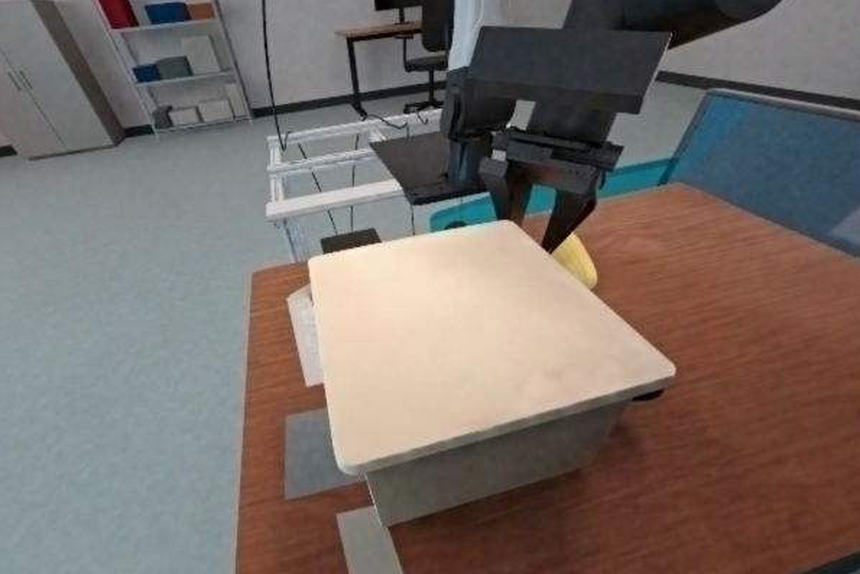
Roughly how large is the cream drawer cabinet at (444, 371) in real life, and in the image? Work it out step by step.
Real size ≈ 14.9 cm
Edge pixels: (326, 396), (637, 331)
Apparent size = √((637 - 326)² + (396 - 331)²) = 318 px
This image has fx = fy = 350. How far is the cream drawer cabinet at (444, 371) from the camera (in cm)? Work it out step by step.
Distance = focal length · real size / apparent size = 350 · 14.9 / 318 = 16.4 cm
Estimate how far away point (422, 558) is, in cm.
19.2
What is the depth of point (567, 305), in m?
0.18
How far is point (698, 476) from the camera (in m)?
0.21
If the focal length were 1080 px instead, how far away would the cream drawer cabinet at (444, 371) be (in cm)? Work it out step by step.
Distance = focal length · real size / apparent size = 1080 · 14.9 / 318 = 50.6 cm
